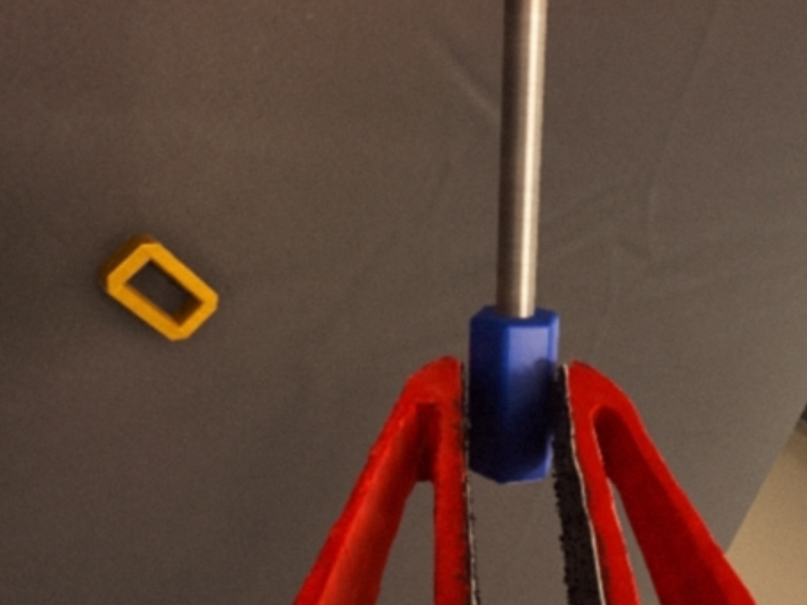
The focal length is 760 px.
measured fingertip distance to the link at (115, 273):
12.6 cm
